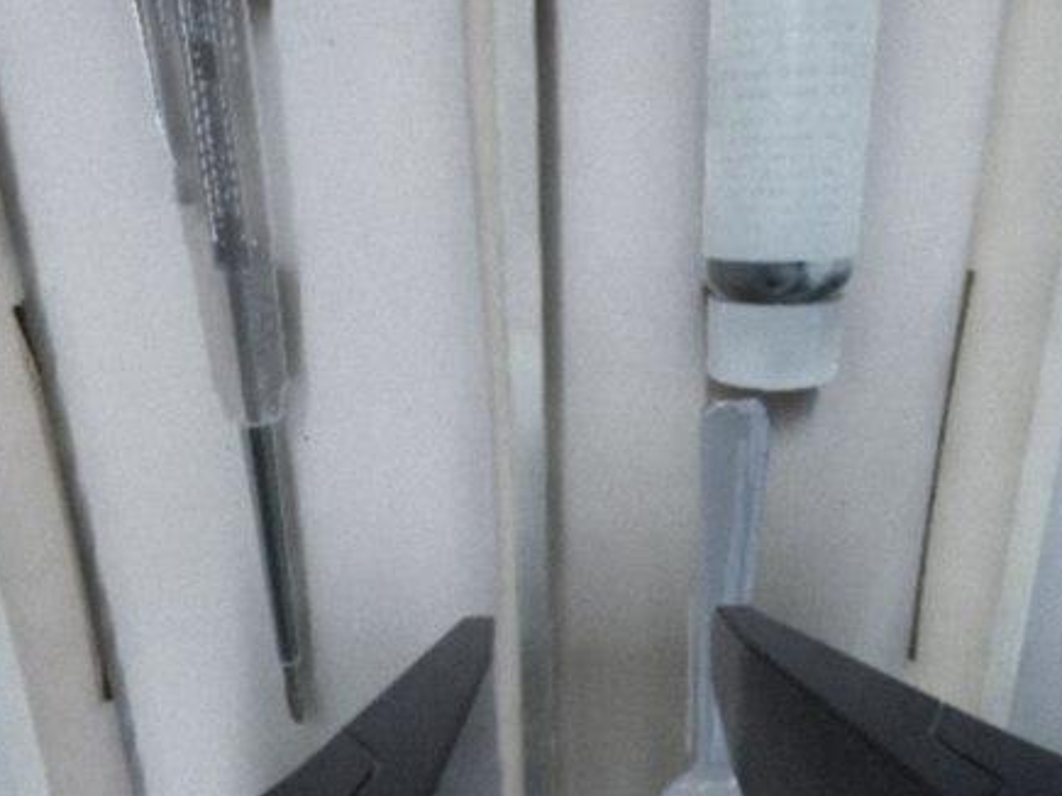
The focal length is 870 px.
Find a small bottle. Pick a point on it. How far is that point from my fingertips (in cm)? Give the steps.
Where the fingertips would meet: pixel (604, 650), depth ≈ 11.2 cm
Small bottle: pixel (794, 140), depth ≈ 12.4 cm
Forward = object depth - fingertip depth = 12.4 - 11.2 = 1.2 cm
Right of the fingertips ≈ 2.8 cm
Down from the fingertips ≈ -7.0 cm
Distance = √(forward² + right² + down²) = √(1.2² + 2.8² + (-7.0)²) = 7.6 cm
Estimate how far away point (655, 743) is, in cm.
19.1
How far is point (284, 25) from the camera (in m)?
0.138
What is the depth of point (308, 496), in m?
0.166
